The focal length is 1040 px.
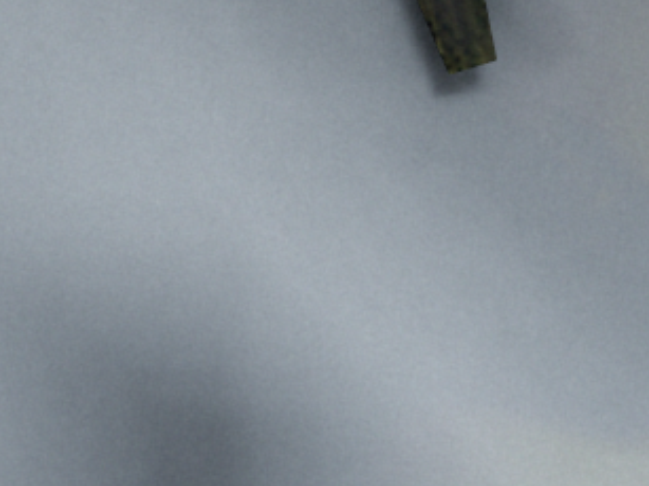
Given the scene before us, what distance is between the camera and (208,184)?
0.151 metres

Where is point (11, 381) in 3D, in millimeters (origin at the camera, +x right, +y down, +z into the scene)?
(-46, 20, 151)

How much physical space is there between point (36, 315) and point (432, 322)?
0.192 ft

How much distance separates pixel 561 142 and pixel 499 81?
13 mm

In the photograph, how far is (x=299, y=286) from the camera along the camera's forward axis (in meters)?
0.154

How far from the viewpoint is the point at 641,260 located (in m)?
0.159

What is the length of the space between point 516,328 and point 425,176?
0.027 metres

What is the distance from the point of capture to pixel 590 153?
0.514 feet

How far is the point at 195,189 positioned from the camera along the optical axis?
151mm

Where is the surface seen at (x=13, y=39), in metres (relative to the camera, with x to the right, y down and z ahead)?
(-0.044, -0.029, 0.146)

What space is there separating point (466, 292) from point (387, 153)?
2.4 cm

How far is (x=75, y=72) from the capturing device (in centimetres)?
14.8

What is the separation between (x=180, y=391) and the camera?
0.506 ft

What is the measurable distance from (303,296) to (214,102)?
0.031 meters

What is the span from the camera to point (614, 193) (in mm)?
158

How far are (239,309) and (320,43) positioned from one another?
41 mm

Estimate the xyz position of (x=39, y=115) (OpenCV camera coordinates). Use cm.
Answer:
(-4.0, -1.8, 14.8)

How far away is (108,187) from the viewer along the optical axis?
0.150m
